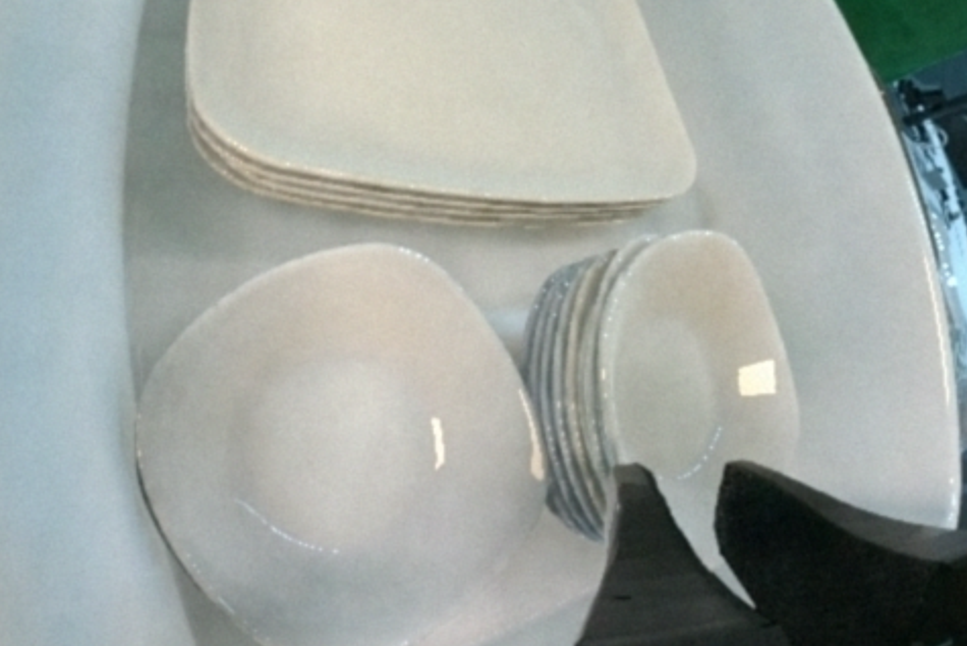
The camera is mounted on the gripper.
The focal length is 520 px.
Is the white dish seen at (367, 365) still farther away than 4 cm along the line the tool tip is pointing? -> Yes.
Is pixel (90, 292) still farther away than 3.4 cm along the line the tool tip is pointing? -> No.
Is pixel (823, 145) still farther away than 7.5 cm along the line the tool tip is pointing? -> Yes.
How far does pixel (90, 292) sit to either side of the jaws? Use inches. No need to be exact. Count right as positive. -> -6
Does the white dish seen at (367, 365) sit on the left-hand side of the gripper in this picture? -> Yes.
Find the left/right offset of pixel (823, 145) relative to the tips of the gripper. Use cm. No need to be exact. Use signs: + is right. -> +16
